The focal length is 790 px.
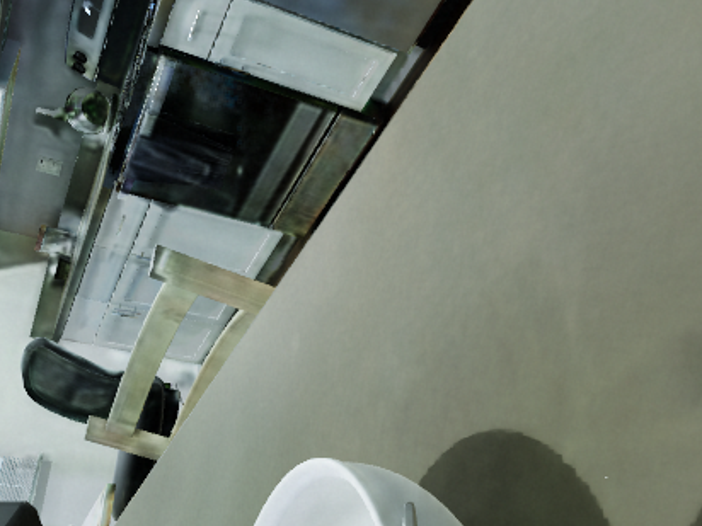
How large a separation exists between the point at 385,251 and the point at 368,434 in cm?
9.8

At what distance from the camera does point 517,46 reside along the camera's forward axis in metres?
0.34

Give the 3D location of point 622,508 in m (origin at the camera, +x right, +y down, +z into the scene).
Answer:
(0.079, 0.071, 0.225)

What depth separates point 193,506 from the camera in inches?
26.95

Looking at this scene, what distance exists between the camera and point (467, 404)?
315 millimetres

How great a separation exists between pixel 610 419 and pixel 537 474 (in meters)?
0.04

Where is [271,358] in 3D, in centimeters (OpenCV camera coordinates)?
(-5.6, 6.9, 57.3)

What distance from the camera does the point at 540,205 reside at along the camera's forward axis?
29.8 cm

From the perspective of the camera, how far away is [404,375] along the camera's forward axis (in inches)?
14.64

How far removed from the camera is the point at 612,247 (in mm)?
254

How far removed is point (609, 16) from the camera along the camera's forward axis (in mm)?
284

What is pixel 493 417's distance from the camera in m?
0.30

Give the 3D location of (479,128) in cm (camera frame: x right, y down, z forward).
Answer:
(5.9, -6.2, 35.8)

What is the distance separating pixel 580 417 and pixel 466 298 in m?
0.09

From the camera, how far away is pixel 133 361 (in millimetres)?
1121

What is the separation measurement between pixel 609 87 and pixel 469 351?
11.8 cm
